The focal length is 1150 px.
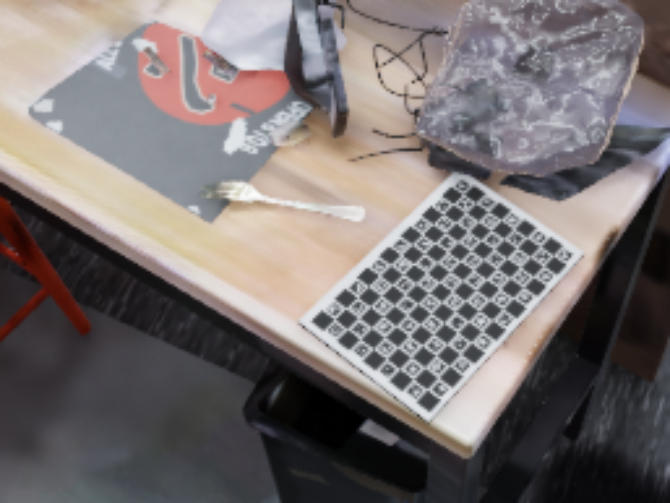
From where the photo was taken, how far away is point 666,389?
92.94 inches

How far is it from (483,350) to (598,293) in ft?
2.06

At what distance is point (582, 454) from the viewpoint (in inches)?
90.05

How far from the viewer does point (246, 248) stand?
139.8 cm

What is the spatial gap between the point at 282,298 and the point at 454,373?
0.736 feet

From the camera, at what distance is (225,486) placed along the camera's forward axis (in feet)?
7.46

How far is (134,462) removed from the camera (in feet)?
7.57

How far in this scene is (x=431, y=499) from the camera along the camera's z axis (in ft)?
4.79

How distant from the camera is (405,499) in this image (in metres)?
1.58

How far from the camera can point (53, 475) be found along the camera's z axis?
7.543 feet

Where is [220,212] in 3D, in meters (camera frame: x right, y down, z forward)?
(-0.139, -0.047, 1.426)

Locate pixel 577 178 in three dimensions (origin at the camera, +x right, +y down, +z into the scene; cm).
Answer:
(30.4, -9.1, 142.6)

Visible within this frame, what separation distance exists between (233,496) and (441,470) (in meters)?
0.98

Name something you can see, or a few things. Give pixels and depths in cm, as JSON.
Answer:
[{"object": "grey flat sheet", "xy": [123, 110], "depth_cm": 152.0}]

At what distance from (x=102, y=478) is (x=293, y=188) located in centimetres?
107.5
